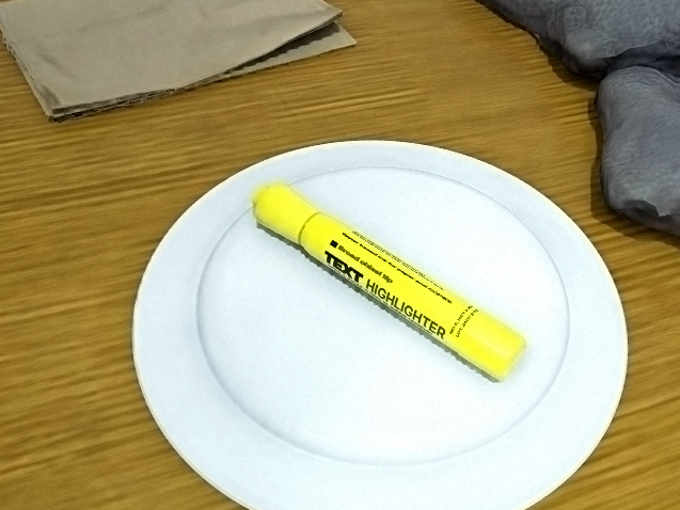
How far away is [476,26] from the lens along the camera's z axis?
42.2 centimetres

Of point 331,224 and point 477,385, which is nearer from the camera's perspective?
point 477,385

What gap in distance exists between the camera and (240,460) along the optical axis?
24.3 cm

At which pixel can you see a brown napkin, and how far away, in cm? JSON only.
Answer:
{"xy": [73, 58], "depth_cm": 38.4}

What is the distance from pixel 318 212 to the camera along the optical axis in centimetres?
28.6

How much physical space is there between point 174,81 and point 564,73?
204 mm

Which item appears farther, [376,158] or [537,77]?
[537,77]

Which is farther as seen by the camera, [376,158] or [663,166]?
[376,158]

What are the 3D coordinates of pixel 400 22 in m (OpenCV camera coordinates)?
(0.035, -0.133, 0.422)

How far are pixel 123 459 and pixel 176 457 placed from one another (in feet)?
0.06

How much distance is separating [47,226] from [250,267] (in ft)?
0.30

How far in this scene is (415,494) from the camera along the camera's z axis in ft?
0.77

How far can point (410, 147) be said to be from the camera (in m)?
0.35

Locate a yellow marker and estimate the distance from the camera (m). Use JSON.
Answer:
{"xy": [458, 325], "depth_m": 0.250}

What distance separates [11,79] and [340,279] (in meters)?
0.21

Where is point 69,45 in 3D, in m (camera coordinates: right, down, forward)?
(-0.136, -0.107, 0.391)

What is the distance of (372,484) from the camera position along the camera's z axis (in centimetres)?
23.7

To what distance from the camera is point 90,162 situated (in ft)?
1.12

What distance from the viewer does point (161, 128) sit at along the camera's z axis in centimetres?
35.7
